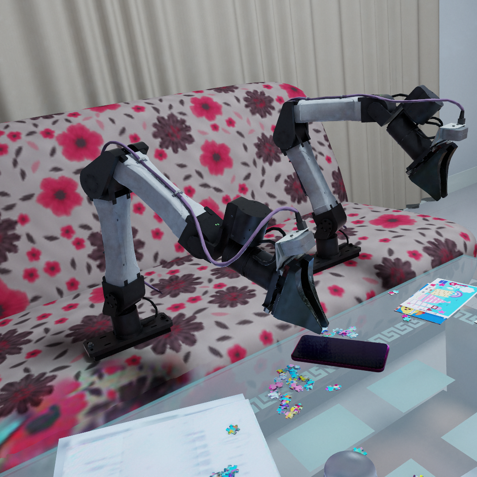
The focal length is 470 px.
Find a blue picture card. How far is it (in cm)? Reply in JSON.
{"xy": [425, 315], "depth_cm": 96.0}
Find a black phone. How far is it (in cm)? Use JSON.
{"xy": [377, 352], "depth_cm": 85.2}
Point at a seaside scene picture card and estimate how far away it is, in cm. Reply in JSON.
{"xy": [454, 293], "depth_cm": 102.6}
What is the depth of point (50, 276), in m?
1.377
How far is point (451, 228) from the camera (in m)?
1.500
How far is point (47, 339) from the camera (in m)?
1.156
